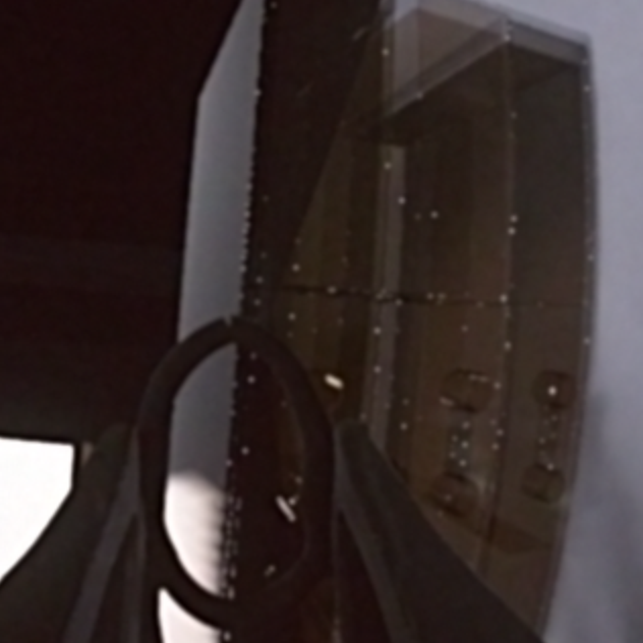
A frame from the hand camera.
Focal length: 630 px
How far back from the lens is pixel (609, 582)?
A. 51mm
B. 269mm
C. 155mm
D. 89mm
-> C
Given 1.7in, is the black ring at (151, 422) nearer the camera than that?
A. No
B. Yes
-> A
